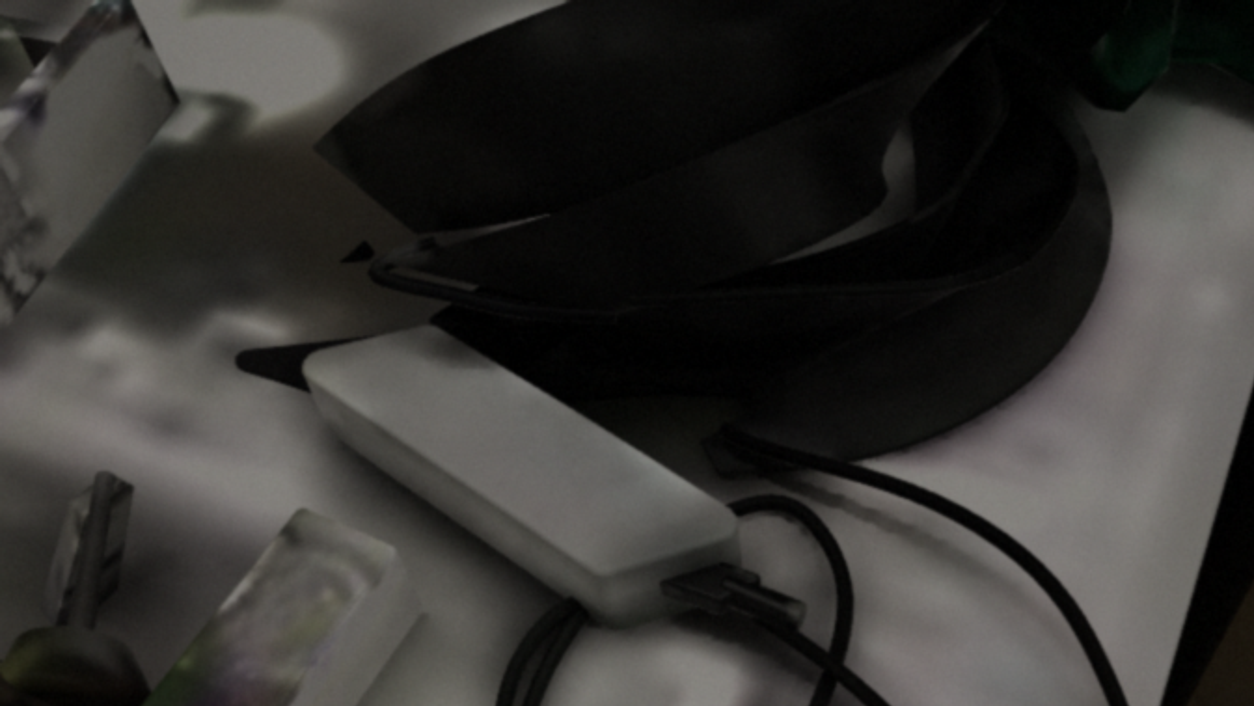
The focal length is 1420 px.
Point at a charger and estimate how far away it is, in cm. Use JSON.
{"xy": [600, 487], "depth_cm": 32.6}
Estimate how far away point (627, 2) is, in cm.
31.9
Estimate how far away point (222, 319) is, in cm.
40.2
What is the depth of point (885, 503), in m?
0.351
